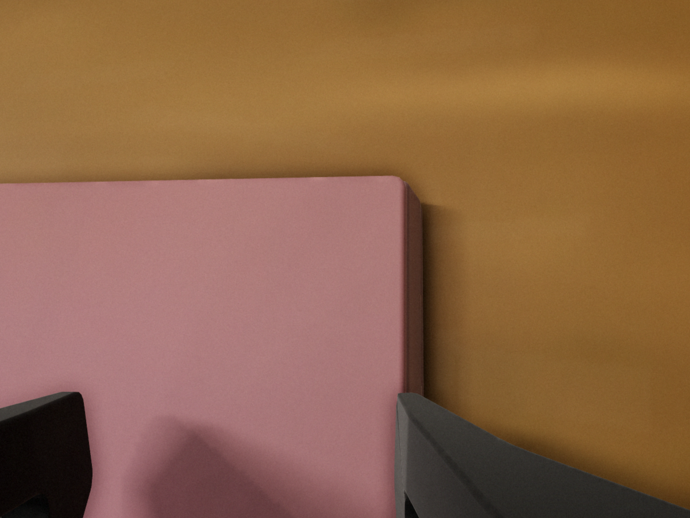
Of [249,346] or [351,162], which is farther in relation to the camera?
[351,162]

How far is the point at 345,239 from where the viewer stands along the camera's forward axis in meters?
0.119

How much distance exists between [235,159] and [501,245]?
5.1 cm

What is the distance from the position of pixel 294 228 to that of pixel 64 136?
56mm

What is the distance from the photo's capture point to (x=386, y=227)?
0.390 feet

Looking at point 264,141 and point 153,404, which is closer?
point 153,404

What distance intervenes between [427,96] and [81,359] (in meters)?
0.075

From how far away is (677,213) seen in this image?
0.126 metres

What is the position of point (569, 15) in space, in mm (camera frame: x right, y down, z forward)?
(41, -45, 140)

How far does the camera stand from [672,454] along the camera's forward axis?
0.379 ft

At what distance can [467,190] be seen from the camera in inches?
5.20

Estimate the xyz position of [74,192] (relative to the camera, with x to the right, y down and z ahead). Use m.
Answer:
(-0.046, -0.011, 0.128)

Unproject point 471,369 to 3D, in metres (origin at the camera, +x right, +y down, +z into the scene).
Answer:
(0.020, 0.018, 0.123)

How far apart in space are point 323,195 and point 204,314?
0.088ft

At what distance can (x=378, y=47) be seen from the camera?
0.143m

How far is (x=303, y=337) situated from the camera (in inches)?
4.54

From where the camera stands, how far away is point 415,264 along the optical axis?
0.123 metres

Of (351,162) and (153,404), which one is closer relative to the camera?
(153,404)

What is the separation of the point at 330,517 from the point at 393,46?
3.33 inches

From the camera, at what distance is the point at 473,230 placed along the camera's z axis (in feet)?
0.426
